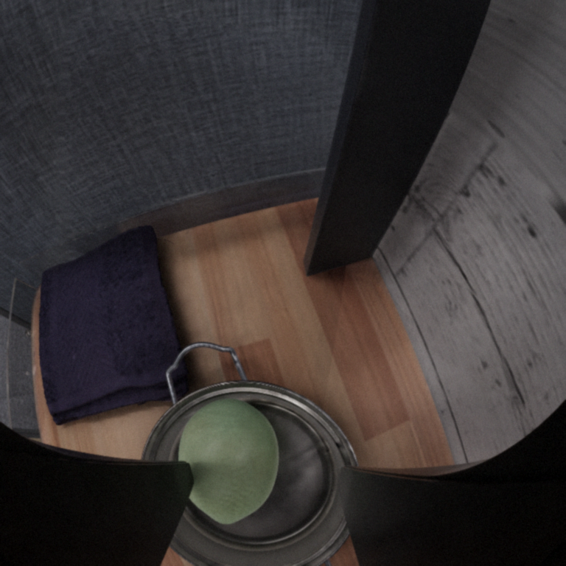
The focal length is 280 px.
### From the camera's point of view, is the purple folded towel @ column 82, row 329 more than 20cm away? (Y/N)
N

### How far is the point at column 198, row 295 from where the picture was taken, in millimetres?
164mm

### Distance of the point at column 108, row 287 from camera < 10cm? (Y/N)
N

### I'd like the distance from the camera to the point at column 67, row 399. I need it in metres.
0.115m

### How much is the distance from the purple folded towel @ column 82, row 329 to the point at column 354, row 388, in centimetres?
16.2cm

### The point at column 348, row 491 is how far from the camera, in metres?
0.070m

